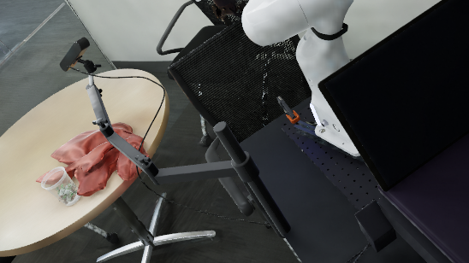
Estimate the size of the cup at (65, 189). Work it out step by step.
True size ≈ 13.9 cm
Opposite edges: (48, 172), (76, 201)
Size in the image = √((76 - 48)² + (201 - 172)²) = 40 px
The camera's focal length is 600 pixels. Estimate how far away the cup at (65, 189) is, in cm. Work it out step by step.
Distance from the camera = focal length × true size / size in the image = 600 × 13.9 / 40 = 208.5 cm
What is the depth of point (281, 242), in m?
2.497
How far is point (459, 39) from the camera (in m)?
1.085
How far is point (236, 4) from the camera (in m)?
2.029
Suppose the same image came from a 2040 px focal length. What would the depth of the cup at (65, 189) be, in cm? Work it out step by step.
Distance from the camera = focal length × true size / size in the image = 2040 × 13.9 / 40 = 708.9 cm
